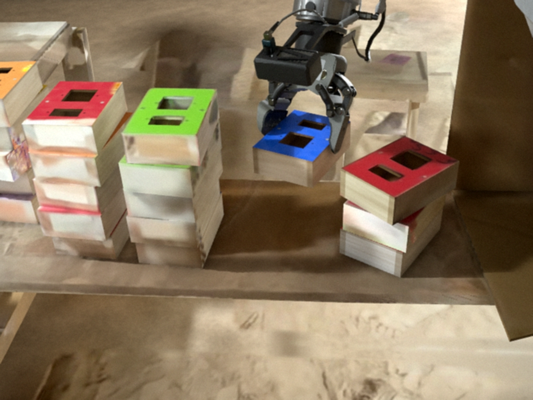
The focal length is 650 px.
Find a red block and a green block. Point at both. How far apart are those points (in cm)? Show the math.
Red block: pixel (426, 173), depth ≈ 72.8 cm
Green block: pixel (157, 140), depth ≈ 67.8 cm
Offset across the image ≈ 29.6 cm
Depth offset = 72.8 - 67.8 = 5.0 cm
Total distance = sqrt(offset across the image^2 + depth offset^2) = sqrt(29.6^2 + 5.0^2) = 30.0 cm
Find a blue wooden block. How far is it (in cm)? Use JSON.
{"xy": [302, 159], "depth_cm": 76.3}
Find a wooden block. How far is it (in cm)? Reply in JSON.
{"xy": [94, 175], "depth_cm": 72.5}
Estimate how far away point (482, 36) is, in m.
0.760
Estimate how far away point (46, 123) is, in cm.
70.3
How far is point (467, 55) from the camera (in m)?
0.775
